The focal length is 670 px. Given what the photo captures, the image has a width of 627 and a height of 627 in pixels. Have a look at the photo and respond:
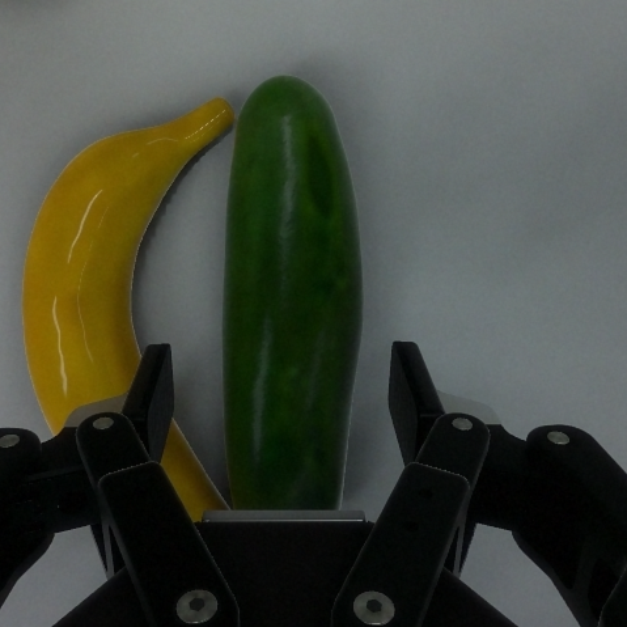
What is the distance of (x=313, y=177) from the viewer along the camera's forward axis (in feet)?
0.666

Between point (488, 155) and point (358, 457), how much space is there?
4.87 inches

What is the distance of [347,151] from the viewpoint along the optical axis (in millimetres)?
234

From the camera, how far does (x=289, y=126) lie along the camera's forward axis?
201 millimetres

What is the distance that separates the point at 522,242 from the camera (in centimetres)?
24.6

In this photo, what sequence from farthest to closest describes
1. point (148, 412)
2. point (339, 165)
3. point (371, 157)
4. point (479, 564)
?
point (479, 564), point (371, 157), point (339, 165), point (148, 412)

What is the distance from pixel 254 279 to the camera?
20.7cm

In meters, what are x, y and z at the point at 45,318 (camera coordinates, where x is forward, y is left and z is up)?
(0.213, 0.087, -0.002)

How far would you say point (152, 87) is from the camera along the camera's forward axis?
0.740 ft

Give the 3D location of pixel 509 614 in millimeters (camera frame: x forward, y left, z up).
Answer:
(287, -81, -124)

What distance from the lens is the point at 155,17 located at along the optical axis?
0.220 meters

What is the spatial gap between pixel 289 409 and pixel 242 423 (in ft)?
0.058

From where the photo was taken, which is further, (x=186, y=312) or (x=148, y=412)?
(x=186, y=312)

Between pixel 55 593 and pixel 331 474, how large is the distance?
0.135 metres

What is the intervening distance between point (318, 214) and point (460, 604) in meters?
0.125

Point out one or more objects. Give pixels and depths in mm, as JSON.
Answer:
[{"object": "green cucumber", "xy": [280, 278], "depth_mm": 205}, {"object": "yellow banana", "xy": [101, 360], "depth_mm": 219}]

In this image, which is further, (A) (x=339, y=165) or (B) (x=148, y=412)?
(A) (x=339, y=165)

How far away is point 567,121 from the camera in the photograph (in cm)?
23.5
